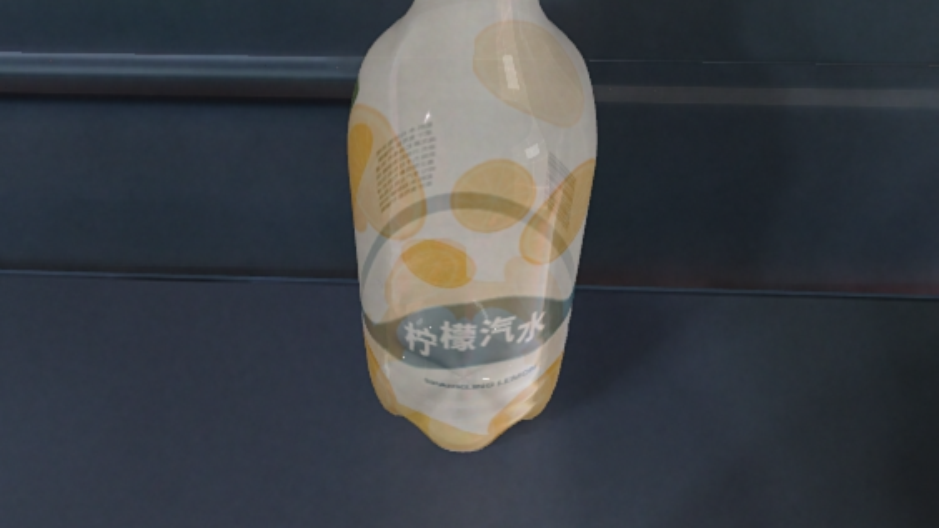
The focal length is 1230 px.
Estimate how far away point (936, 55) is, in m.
0.374
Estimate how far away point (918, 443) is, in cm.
42.2
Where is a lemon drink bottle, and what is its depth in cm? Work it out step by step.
Location: (498, 130)
Edge pixels: (349, 171), (594, 171)
Size in the image = 594 - 349 = 245 px
Physical size ≈ 6.4 cm
Depth = focal length · physical size / size in the image = 1230 · 6.4 / 245 = 32.1 cm
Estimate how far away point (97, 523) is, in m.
0.411
